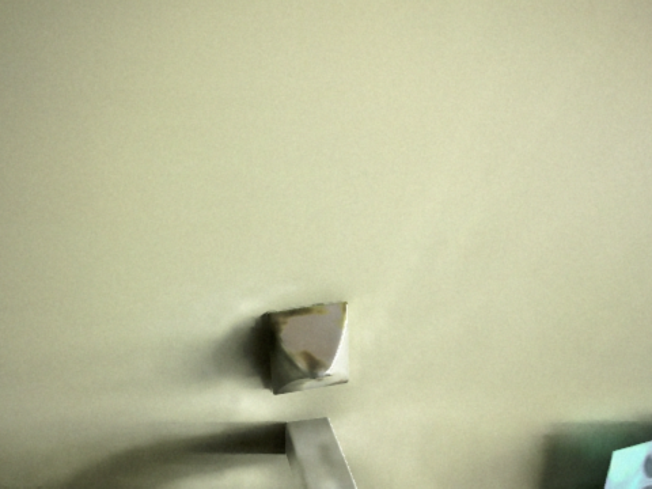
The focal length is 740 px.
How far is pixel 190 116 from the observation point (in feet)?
0.365

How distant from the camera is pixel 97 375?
124 millimetres

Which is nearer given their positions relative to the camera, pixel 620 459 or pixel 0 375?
pixel 0 375

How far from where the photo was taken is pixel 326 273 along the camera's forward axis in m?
0.128

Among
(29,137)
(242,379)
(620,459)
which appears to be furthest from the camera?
(620,459)

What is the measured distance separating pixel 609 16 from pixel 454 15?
0.028 m

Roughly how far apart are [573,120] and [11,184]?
9.3 cm

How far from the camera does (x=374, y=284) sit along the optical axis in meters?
0.131

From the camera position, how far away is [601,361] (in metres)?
0.152

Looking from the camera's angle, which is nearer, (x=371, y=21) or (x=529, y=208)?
(x=371, y=21)

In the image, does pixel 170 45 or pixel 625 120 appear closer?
pixel 170 45

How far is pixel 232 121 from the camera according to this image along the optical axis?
0.372 feet

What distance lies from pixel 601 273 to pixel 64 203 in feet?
0.325

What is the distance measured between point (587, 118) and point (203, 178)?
0.068 metres

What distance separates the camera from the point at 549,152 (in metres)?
0.130

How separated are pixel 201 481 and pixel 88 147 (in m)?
0.066

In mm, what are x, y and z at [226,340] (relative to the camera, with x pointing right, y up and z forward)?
(-17, -17, 127)

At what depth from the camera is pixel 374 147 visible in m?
0.121

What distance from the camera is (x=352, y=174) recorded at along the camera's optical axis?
122 mm

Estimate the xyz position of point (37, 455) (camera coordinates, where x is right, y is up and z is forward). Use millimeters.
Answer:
(-50, -36, 126)

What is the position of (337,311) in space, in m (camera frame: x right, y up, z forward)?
(0.002, -0.012, 0.129)

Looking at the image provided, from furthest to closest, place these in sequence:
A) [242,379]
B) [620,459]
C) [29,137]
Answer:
[620,459]
[242,379]
[29,137]

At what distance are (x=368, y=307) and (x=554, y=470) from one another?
0.063m
